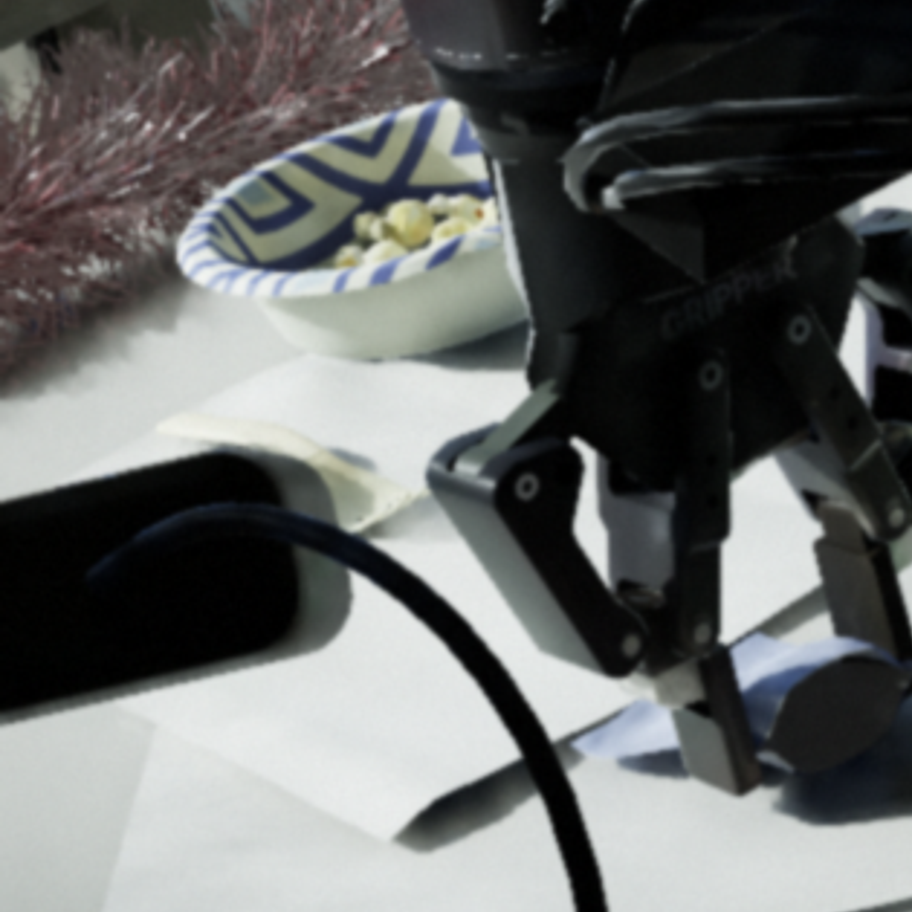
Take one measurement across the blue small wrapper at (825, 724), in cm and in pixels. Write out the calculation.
Actual size ≈ 3.1 cm
Opposite edges: (824, 772), (828, 637)
Size in the image = √((828 − 824)² + (772 − 637)²) = 135 px
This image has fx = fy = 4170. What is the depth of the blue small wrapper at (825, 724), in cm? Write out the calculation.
Distance from the camera = focal length × actual size ÷ size in the image = 4170 × 3.1 ÷ 135 = 95.8 cm
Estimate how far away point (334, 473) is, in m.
1.16
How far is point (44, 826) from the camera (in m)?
1.02
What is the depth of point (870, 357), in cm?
94.9
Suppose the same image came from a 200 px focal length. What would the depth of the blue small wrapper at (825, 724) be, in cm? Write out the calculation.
Distance from the camera = focal length × actual size ÷ size in the image = 200 × 3.1 ÷ 135 = 4.6 cm
